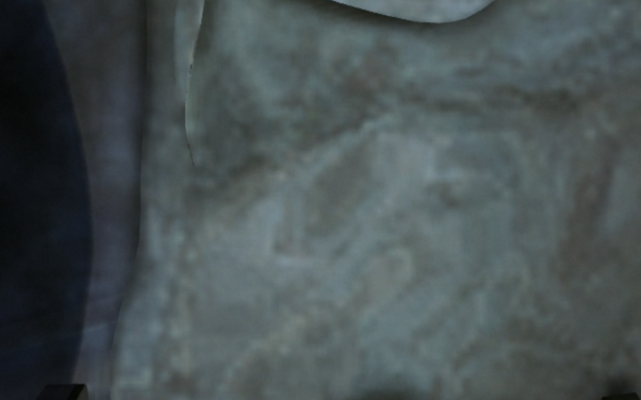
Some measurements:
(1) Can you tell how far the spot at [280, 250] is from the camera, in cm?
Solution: 14.7 centimeters
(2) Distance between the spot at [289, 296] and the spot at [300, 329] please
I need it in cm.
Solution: 0.6 centimeters
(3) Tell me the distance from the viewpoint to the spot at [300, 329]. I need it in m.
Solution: 0.151 meters
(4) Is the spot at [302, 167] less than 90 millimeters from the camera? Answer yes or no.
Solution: No
